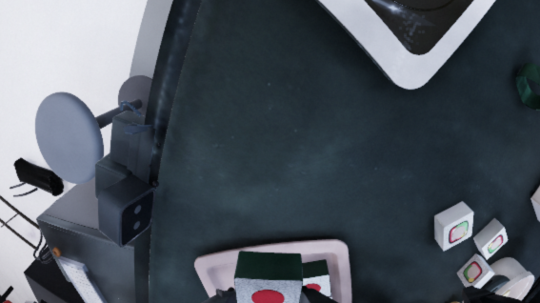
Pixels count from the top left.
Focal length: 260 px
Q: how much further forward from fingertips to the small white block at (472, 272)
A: 3.8 inches along the approach axis.
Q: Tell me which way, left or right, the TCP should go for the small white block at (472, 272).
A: The answer is right.
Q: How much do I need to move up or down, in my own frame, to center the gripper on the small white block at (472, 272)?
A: The small white block at (472, 272) is 3.0 inches down.
